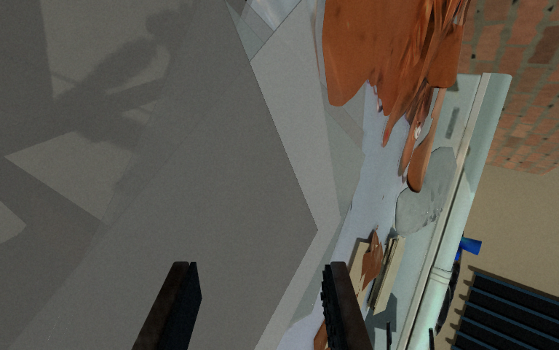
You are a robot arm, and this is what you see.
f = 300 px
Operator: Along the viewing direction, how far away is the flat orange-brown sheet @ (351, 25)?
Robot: 237 millimeters
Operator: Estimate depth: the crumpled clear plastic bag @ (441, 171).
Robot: 775 millimeters
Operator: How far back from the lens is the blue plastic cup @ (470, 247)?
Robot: 1049 millimeters
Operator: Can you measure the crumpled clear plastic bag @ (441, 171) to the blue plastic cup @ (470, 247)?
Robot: 458 millimeters
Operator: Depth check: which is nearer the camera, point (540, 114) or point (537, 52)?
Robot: point (537, 52)
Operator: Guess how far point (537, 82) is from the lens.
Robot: 1150 millimeters
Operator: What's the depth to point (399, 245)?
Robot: 725 millimeters
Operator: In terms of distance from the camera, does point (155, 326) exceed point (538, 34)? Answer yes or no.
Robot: no
